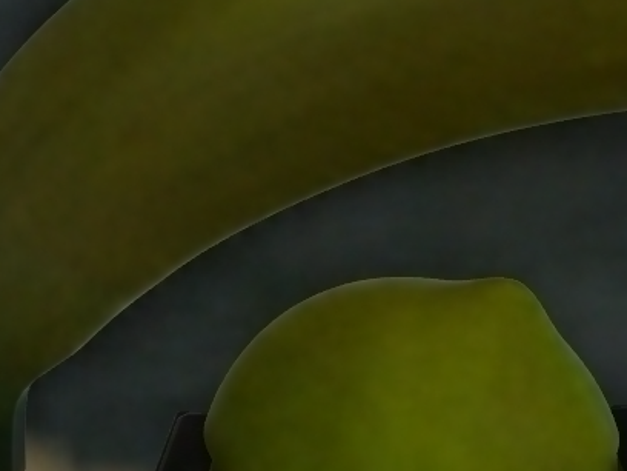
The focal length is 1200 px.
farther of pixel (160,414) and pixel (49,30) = pixel (160,414)
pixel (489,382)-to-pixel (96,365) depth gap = 6 centimetres
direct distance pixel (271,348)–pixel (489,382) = 3 centimetres
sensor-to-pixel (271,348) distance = 14 centimetres
